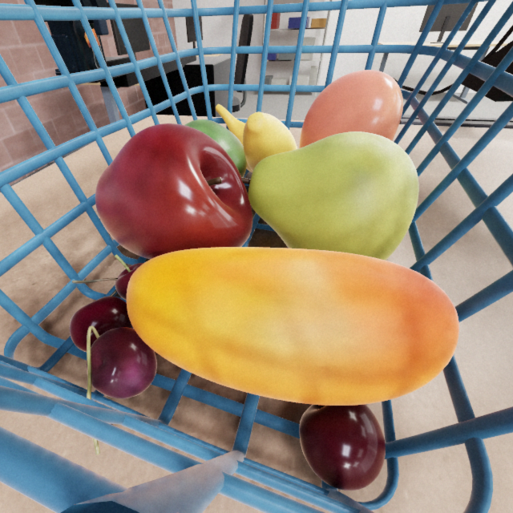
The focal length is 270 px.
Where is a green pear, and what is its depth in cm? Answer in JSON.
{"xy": [353, 186], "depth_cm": 10.9}
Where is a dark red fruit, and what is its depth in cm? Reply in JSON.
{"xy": [151, 193], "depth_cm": 11.1}
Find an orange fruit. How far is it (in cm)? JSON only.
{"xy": [389, 346], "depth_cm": 6.5}
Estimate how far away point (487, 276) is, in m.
0.156
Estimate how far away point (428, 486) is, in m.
0.088
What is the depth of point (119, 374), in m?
0.094
